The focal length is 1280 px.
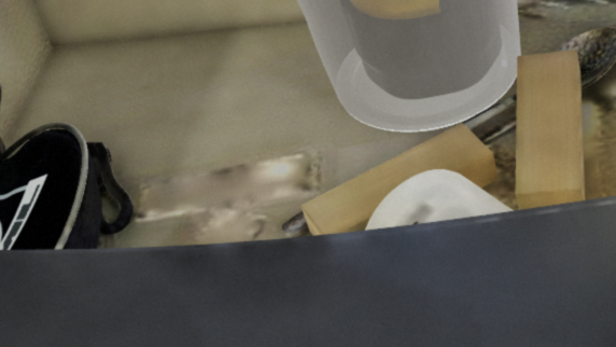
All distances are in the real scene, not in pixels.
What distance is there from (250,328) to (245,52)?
0.27 metres

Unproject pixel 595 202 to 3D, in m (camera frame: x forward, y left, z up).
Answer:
(0.329, -0.074, -0.007)

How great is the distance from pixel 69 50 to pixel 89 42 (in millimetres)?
11

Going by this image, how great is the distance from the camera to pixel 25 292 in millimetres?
385

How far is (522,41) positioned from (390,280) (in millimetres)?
254

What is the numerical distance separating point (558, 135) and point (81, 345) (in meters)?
0.21

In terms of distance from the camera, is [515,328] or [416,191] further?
[416,191]

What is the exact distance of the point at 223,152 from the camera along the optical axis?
1.887 feet

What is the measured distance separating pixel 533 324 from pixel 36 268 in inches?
5.66

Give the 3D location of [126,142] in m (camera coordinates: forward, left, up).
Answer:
(0.598, 0.083, 0.014)

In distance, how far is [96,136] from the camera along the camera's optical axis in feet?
2.00

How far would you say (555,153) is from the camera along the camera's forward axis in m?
0.49

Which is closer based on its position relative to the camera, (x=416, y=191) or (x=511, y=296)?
(x=511, y=296)

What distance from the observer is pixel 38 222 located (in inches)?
20.55

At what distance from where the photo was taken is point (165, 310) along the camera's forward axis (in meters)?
0.38

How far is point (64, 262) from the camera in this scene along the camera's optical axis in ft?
1.22

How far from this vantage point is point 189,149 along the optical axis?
58.3cm

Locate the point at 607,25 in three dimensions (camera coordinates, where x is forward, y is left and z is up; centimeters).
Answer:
(57.4, -13.6, 6.7)

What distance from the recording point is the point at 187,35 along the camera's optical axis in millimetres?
654

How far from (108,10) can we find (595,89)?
0.839ft
